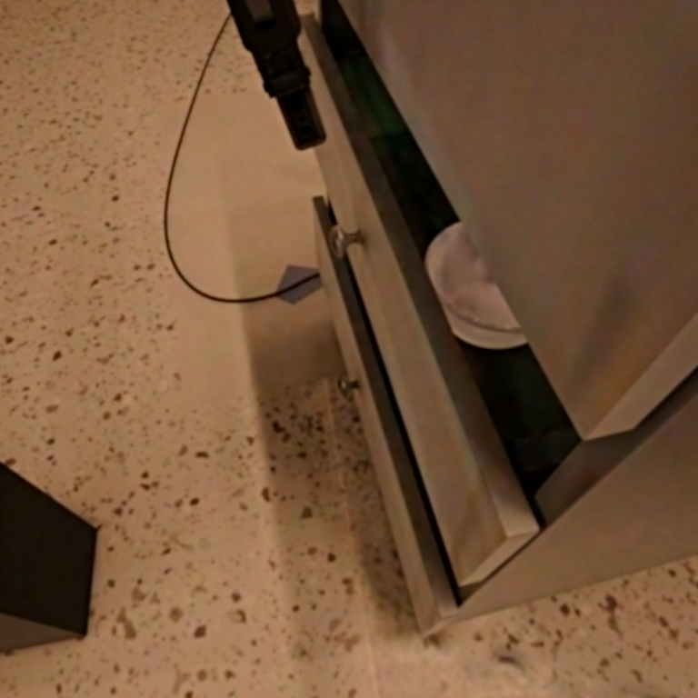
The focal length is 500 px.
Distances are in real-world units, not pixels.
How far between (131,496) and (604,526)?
693mm

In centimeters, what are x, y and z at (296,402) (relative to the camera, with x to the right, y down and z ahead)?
(-9.0, 9.2, 86.7)

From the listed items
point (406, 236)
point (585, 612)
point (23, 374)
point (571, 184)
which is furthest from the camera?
point (23, 374)

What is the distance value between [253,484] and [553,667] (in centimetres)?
47.5

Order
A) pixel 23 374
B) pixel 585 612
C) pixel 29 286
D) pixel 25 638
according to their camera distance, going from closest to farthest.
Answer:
1. pixel 25 638
2. pixel 585 612
3. pixel 23 374
4. pixel 29 286

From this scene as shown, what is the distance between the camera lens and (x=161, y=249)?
3.559 ft

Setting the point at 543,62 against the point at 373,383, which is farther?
the point at 373,383

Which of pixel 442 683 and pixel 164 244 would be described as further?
pixel 164 244

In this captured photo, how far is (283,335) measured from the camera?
0.950 metres

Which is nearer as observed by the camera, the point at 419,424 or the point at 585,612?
the point at 419,424

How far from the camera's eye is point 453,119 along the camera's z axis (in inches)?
8.34

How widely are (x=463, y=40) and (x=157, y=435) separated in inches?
30.70

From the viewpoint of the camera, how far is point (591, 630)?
66.7 cm

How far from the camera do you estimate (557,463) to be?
281 millimetres

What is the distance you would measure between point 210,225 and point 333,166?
68.3 cm

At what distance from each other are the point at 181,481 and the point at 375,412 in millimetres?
396

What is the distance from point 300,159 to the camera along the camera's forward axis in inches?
50.05

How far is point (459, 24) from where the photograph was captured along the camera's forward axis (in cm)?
19.1

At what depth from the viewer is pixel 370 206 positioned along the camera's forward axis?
1.283ft

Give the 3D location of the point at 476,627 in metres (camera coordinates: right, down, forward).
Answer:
(0.170, 0.371, 0.669)

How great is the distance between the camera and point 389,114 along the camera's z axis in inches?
24.42

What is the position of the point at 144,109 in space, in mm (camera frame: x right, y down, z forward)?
(-571, -670, 1408)

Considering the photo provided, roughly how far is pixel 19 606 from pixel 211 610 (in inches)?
9.28
